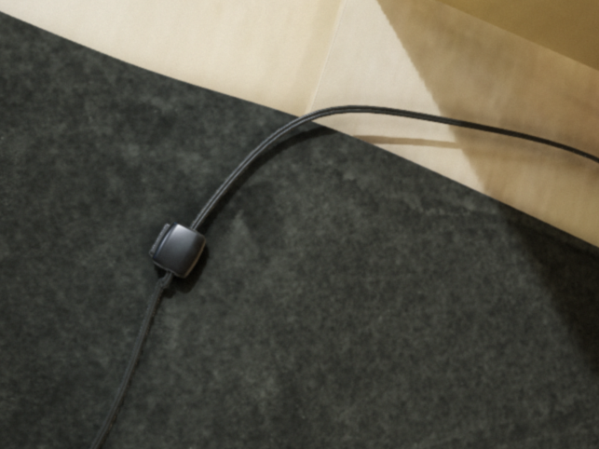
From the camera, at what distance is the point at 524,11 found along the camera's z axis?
0.393 m

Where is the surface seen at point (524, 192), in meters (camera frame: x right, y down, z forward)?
(0.116, -0.016, 0.408)

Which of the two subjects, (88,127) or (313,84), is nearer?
(88,127)

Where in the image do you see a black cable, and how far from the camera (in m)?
(228, 183), 0.364 m

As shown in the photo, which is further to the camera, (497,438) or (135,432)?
(497,438)

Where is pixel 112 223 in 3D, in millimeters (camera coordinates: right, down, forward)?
(-85, -1, 365)

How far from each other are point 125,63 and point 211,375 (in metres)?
0.150

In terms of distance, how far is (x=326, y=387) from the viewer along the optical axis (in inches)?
14.41

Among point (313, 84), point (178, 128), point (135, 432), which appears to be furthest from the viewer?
point (313, 84)

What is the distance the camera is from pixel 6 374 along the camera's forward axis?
0.349 m

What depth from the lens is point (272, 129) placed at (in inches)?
14.83

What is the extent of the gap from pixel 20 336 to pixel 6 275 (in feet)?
0.090

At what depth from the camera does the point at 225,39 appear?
1.290 feet

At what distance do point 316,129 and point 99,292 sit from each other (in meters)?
0.124

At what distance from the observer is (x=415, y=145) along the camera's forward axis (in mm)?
397

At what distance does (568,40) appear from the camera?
406 mm

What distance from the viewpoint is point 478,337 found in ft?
1.277

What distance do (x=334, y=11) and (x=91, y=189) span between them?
5.98 inches

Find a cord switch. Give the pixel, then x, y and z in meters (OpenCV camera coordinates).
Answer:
(186, 249), at (-0.049, 0.011, 0.351)
